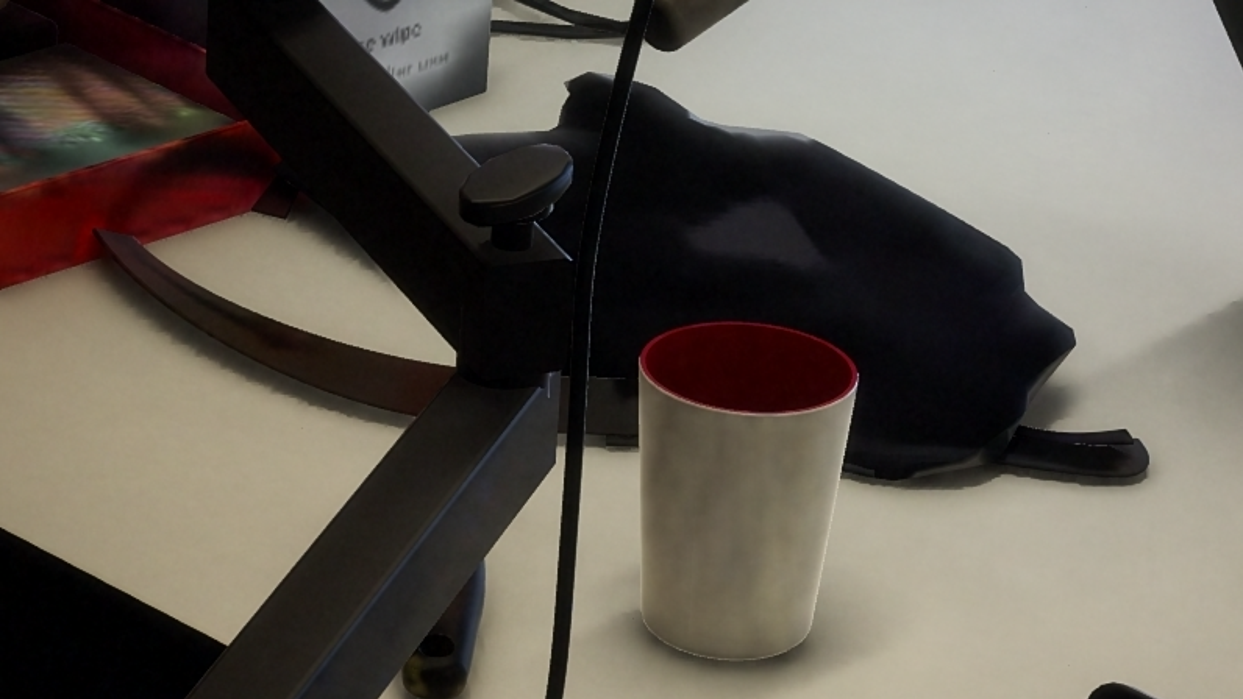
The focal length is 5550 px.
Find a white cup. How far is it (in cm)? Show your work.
Location: (728, 489)
Edge pixels: (748, 323), (748, 659)
Apparent span = 659 - 323 = 336 px
Physical span ~ 13.2 cm
Depth = focal length * physical span / apparent span = 5550 * 13.2 / 336 = 218.0 cm
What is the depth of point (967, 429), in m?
2.294
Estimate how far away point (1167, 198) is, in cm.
259.0
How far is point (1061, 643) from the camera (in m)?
2.175
